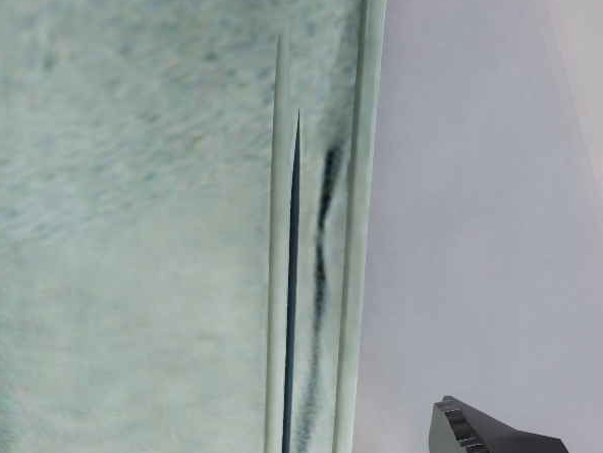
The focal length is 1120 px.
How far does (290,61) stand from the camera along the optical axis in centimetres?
15.2

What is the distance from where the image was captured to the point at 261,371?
183 mm

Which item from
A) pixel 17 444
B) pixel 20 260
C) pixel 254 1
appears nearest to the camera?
pixel 254 1

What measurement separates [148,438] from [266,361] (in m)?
0.025

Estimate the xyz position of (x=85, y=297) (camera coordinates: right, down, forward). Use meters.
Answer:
(-0.033, 0.011, 0.171)

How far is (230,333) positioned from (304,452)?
0.031m

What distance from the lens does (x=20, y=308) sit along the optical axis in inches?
6.78

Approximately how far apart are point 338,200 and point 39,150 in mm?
45

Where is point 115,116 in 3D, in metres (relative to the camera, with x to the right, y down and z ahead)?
(-0.025, -0.015, 0.153)

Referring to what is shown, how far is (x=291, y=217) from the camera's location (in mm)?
168

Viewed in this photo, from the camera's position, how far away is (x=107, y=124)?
6.04 inches

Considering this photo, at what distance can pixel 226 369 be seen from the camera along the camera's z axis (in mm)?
182

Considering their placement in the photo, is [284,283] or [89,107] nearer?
[89,107]

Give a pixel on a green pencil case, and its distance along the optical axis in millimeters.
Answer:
(140, 127), 154 millimeters

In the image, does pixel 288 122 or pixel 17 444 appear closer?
pixel 288 122

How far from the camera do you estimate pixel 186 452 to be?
0.191 m

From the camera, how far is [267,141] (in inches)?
6.25
